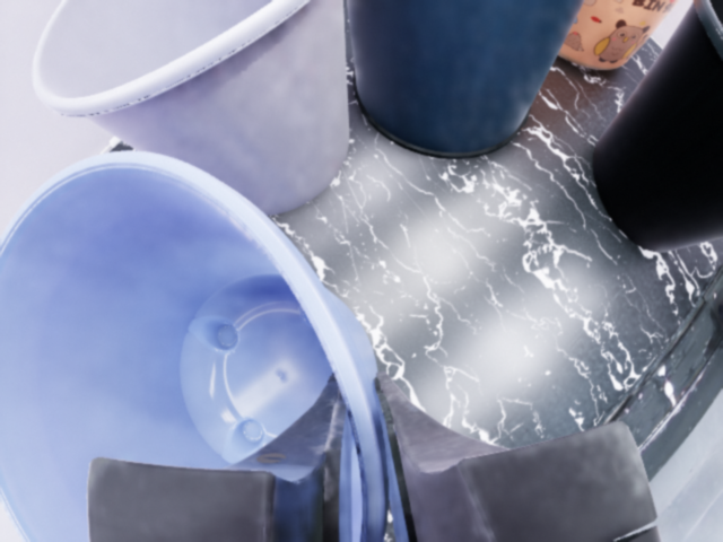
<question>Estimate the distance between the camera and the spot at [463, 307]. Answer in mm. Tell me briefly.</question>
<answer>Around 378 mm.</answer>
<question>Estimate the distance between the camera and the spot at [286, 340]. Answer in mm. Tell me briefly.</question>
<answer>Around 365 mm.</answer>
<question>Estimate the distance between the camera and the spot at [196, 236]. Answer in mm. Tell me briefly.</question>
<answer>Around 222 mm.</answer>
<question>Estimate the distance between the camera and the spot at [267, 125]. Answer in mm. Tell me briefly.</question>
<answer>Around 233 mm.</answer>
